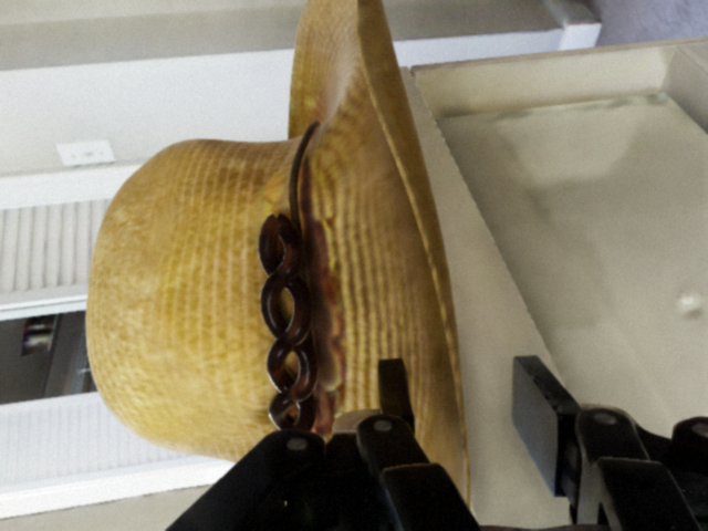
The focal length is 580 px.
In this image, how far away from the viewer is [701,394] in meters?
0.210

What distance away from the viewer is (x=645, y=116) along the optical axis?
0.326 metres

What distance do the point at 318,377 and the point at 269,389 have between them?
0.022 m

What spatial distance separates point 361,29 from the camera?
180 millimetres

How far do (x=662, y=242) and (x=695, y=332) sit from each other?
1.94 inches

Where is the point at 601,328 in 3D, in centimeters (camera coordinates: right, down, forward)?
(9.8, 2.5, 23.0)

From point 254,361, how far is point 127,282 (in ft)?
0.180

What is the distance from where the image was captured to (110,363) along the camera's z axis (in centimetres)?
21.6

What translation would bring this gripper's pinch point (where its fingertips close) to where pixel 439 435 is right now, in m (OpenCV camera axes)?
(-0.005, 0.015, 0.003)

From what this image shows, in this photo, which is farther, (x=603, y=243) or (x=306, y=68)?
(x=306, y=68)

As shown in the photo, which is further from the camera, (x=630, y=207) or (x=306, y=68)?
(x=306, y=68)

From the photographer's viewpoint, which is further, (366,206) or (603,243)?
(603,243)

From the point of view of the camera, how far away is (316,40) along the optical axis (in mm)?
308

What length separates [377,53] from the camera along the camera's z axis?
17.4 cm

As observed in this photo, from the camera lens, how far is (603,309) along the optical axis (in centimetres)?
23.7

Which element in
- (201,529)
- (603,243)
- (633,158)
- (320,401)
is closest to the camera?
(201,529)

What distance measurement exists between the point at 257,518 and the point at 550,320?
165 mm

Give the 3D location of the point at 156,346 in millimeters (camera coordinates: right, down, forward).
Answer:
(-70, 29, 208)

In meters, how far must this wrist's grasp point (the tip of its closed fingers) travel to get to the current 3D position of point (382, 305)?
0.036

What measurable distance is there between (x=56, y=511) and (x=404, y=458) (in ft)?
1.861

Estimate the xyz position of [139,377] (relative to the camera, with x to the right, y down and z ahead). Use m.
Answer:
(-0.079, 0.041, 0.214)

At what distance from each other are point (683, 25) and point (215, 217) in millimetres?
1075

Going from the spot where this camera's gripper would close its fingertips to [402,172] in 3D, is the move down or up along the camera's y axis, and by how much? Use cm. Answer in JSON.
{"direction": "up", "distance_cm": 6.1}

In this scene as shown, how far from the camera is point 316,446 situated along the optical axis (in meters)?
0.118

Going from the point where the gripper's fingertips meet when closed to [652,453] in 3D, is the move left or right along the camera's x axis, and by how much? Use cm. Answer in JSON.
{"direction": "right", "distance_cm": 3.2}

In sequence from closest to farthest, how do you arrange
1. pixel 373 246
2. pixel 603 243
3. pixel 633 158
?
pixel 373 246 < pixel 603 243 < pixel 633 158

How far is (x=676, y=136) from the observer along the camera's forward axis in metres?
0.313
